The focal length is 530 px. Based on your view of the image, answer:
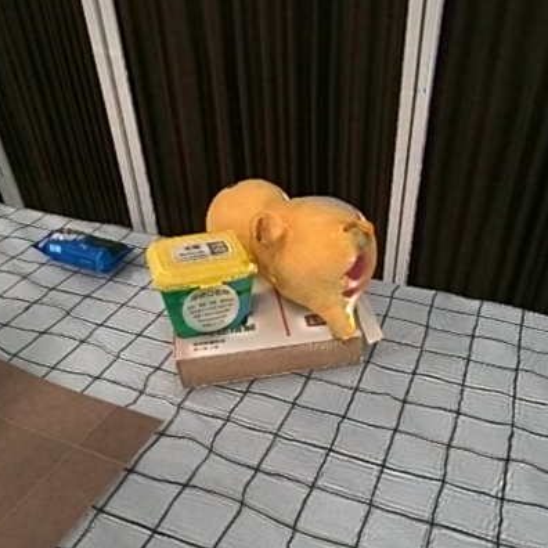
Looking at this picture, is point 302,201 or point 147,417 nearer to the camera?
point 147,417

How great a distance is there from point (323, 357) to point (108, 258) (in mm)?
306

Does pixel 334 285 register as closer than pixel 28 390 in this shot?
Yes

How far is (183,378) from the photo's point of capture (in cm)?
49.4

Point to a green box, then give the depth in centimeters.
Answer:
[197, 302], 48.0 centimeters

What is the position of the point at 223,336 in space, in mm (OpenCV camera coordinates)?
(-46, 60, 506)

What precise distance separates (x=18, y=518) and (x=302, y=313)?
11.41 inches

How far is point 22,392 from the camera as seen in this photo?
0.51 metres

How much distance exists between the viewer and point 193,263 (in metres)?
0.47

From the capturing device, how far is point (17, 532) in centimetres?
38.5

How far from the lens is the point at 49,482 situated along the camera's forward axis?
0.42 metres

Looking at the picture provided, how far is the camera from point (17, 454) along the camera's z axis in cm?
44.6

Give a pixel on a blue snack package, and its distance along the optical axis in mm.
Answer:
(105, 253), 664 mm

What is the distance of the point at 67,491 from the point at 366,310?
0.29 metres

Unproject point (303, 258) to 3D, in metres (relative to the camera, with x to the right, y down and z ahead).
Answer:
(0.027, -0.014, 0.470)

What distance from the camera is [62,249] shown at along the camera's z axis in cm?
67.9

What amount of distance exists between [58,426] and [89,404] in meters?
0.03

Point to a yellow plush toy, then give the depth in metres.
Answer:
(325, 280), 0.467 metres

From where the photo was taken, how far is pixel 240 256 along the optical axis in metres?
0.48

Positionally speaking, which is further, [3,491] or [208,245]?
[208,245]
